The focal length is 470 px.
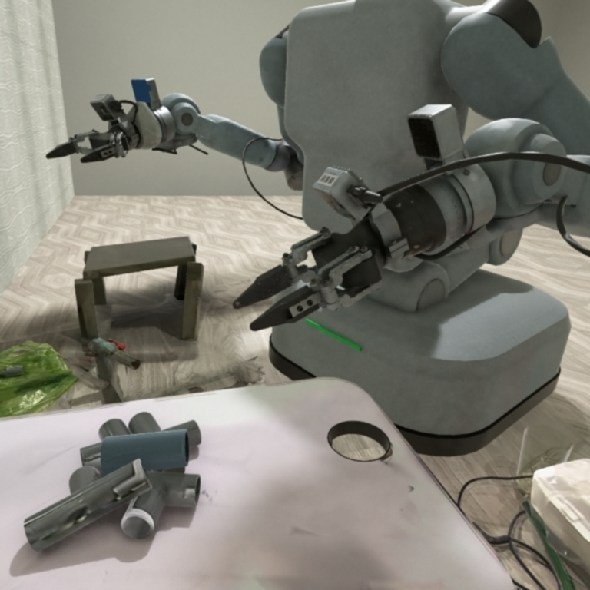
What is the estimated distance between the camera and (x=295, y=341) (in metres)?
1.06

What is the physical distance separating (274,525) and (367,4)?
707mm

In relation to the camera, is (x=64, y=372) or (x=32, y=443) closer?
(x=32, y=443)

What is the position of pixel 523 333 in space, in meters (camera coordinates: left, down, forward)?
(-0.452, 0.075, 0.932)

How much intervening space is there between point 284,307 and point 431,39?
19.51 inches

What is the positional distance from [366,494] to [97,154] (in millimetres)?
701

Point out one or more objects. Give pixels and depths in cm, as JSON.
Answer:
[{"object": "low gray stool", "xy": [165, 253], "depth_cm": 139.6}, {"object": "dark cable", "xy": [494, 540], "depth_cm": 75.8}, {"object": "gray pipe fitting", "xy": [136, 528], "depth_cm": 44.7}, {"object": "teal pipe sleeve", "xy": [157, 449], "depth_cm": 46.9}]

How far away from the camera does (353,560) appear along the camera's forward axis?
1.417 feet

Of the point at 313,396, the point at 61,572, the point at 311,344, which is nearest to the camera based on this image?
the point at 61,572

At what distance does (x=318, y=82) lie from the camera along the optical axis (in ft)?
2.58

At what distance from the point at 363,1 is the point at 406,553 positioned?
0.73 metres

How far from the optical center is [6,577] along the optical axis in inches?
15.73

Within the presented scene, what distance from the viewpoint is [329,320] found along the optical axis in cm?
97.2

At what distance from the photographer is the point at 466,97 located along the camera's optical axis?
0.66 m

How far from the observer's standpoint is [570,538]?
2.251 ft

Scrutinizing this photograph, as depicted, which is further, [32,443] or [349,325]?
[349,325]

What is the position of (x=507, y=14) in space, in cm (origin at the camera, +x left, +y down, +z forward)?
(-27.3, -36.1, 60.6)

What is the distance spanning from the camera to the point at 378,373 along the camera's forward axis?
88.4 centimetres
